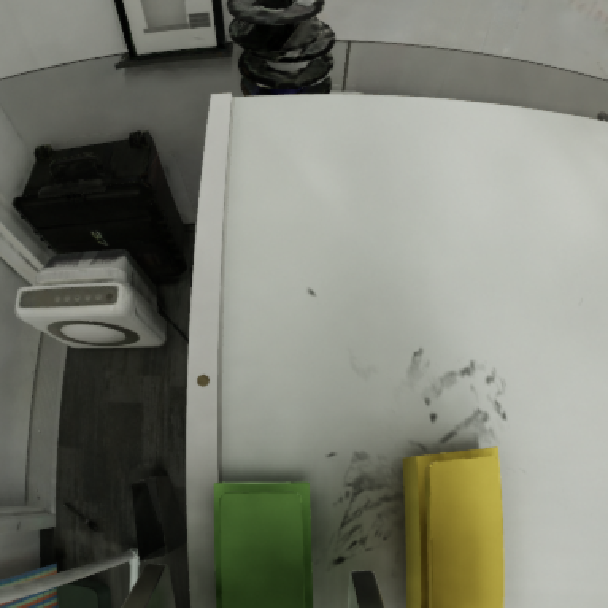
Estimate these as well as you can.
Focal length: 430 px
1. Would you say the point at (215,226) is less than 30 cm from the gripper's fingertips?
Yes.
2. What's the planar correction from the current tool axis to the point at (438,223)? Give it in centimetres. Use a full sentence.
In the tool frame, pointing the fingers straight at the point at (438,223) calls for a shift of 8.0 cm to the right and 12.3 cm up.
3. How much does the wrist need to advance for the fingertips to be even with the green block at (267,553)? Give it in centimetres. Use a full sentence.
The approach depth from the fingertips to the green block at (267,553) is about 0.8 cm.
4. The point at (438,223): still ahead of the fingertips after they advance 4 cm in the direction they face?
Yes.
